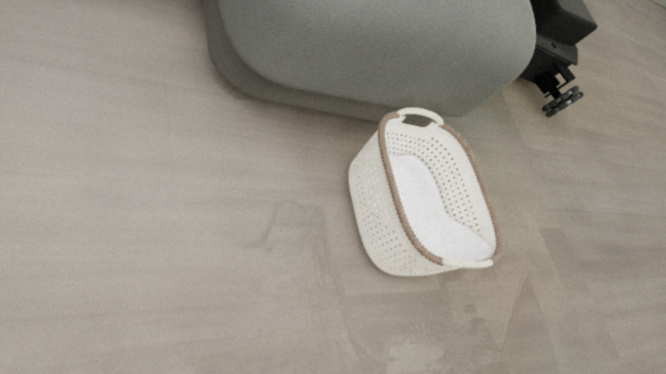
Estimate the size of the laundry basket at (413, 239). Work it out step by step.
Physical span ≈ 30.0 cm
Edges: (400, 109), (440, 272)
Span in pixels = √((440 − 400)² + (272 − 109)²) = 168 px
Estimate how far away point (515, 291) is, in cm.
99.2
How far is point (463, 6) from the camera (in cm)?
71.4
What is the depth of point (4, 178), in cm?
59.8
